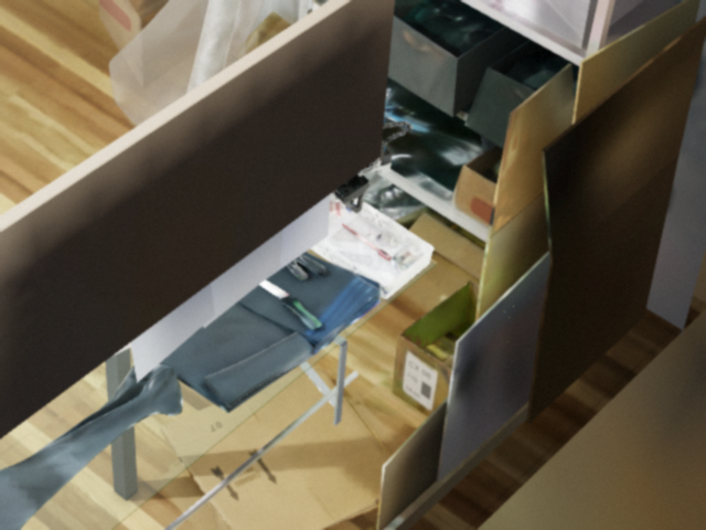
Query: Say how much deeper point (460, 329) sits than point (62, 467).
Result: ~153 cm
Query: How far away from the viewer does the white tray located at (327, 248) sit?
Result: ~397 cm
Query: What's the distance to point (459, 321) from the camera position?
Result: ~508 cm
Query: Depth of point (466, 296) from the viewer?
Result: ~503 cm
Query: What's the depth of point (306, 483) in this frame?
Result: ~467 cm
